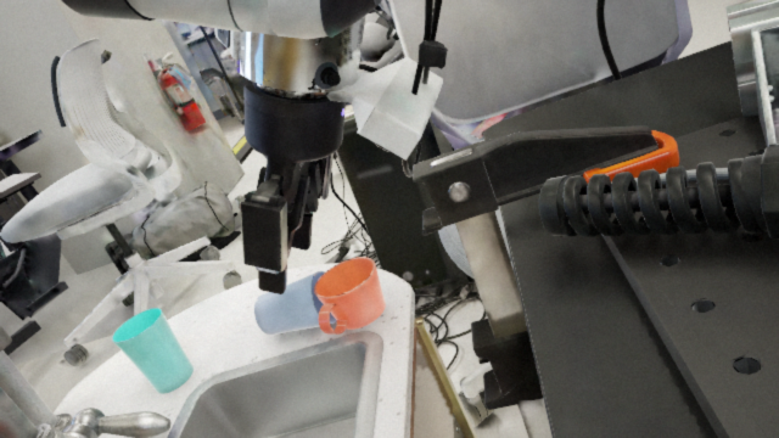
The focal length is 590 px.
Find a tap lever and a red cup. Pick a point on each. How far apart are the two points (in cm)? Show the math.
Tap lever: at (151, 427), depth: about 45.1 cm
Red cup: at (349, 303), depth: about 49.0 cm
Offset across the image: about 17.3 cm
Depth offset = 49.0 - 45.1 = 3.9 cm
Straight-line distance = sqrt(offset across the image^2 + depth offset^2) = sqrt(17.3^2 + 3.9^2) = 17.7 cm
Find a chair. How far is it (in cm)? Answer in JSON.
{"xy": [78, 83], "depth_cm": 172.8}
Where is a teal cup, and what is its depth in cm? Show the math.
Location: (135, 333)
Edges: (130, 317), (186, 381)
Size in the image = sqrt((186 - 130)^2 + (381 - 317)^2) = 85 px
Physical size: about 7.9 cm
Depth = focal length * physical size / size in the image = 590 * 7.9 / 85 = 54.8 cm
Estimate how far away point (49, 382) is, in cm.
201.9
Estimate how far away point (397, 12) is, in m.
0.971
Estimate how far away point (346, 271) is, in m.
0.538
